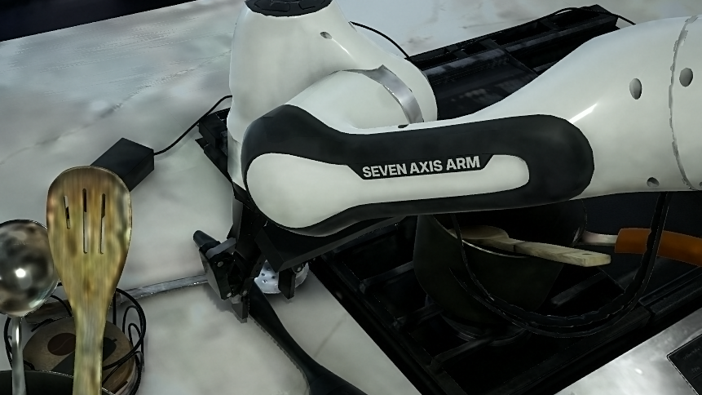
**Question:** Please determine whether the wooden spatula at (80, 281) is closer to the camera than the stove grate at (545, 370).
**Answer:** yep

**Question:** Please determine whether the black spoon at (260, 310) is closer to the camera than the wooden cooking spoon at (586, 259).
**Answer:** nope

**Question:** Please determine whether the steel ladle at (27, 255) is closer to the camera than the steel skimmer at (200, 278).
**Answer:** yep

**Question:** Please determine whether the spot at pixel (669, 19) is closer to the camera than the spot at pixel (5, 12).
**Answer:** yep

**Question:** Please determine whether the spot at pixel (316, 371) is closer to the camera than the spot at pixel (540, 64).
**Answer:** yep

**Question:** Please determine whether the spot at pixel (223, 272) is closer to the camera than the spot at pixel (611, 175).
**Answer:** nope

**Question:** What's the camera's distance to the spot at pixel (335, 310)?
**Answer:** 0.973m

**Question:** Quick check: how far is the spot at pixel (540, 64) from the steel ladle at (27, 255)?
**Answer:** 0.950m

